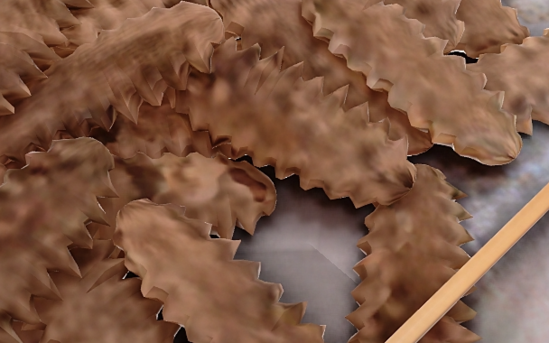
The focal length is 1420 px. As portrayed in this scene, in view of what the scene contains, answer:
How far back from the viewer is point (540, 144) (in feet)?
0.757

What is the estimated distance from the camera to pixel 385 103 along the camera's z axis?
22.6 cm

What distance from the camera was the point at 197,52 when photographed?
220mm

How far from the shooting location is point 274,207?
0.727 ft

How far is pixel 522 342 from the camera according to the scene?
20.7cm

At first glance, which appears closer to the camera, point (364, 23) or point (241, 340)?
point (241, 340)

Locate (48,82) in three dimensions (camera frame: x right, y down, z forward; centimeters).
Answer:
(-3.6, -1.4, 22.6)

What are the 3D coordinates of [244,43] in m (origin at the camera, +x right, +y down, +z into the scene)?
(-0.005, -0.021, 0.230)

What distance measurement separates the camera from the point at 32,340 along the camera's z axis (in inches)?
7.98

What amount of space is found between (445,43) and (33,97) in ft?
0.220

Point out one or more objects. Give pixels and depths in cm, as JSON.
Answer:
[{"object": "tan skewer", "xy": [540, 207], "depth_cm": 21.3}]

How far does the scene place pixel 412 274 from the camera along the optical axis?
0.683ft

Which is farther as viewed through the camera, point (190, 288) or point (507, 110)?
point (507, 110)

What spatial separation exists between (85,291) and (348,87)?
53 millimetres

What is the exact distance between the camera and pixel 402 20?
0.755 ft

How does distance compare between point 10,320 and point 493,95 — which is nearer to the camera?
point 10,320

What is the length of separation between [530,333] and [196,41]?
0.067 metres

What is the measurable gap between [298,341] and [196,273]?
0.057 ft
